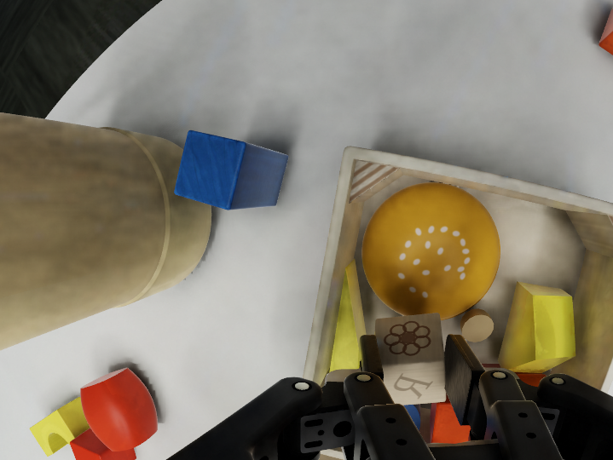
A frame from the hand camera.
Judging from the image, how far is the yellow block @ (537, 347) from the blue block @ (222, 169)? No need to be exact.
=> approximately 16 centimetres
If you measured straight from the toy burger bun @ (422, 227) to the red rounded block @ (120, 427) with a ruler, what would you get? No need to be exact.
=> approximately 22 centimetres
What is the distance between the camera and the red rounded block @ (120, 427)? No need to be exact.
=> approximately 22 centimetres
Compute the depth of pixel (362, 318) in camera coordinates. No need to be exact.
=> approximately 21 centimetres
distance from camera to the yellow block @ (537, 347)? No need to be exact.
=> approximately 16 centimetres
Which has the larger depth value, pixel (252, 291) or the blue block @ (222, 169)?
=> pixel (252, 291)
